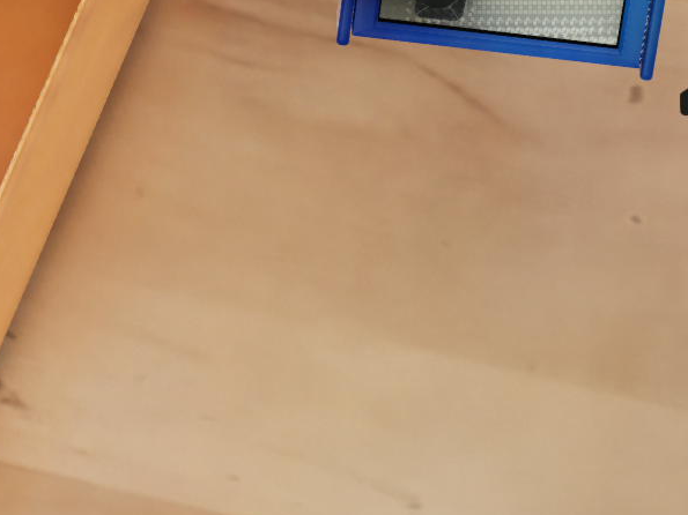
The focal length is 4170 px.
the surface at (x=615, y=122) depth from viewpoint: 937 millimeters.
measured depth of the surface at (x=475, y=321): 925 millimeters.
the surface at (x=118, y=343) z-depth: 928 millimeters.
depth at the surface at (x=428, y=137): 938 millimeters.
